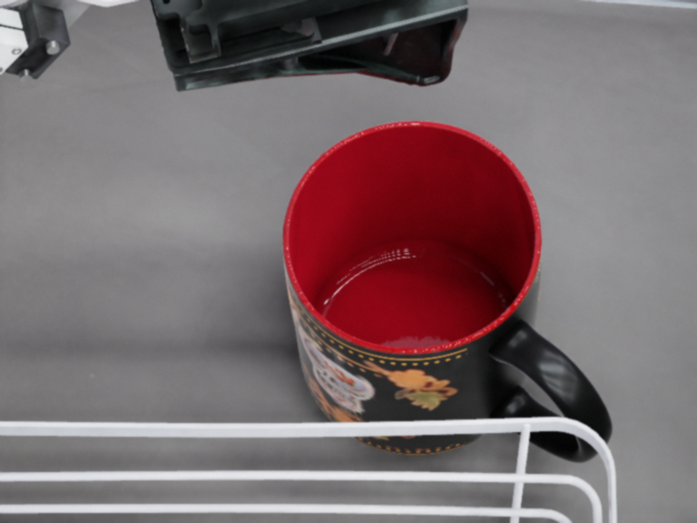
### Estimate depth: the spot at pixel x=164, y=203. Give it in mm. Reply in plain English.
In this image, the depth of the spot at pixel x=164, y=203 is roughly 994 mm.

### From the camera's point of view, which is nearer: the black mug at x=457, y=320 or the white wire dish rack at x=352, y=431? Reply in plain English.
Checking the black mug at x=457, y=320 against the white wire dish rack at x=352, y=431, the one with less depth is the white wire dish rack.

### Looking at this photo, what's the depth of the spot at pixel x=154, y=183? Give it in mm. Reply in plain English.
The camera's distance to the spot at pixel x=154, y=183 comes out to 999 mm.

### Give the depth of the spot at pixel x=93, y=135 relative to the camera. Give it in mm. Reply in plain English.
The camera's distance to the spot at pixel x=93, y=135 comes out to 1011 mm.

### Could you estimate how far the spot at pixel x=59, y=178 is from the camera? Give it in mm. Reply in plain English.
The spot at pixel x=59, y=178 sits 1002 mm from the camera.

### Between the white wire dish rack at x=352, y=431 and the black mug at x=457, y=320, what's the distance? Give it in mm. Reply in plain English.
The distance of the white wire dish rack at x=352, y=431 from the black mug at x=457, y=320 is about 147 mm.

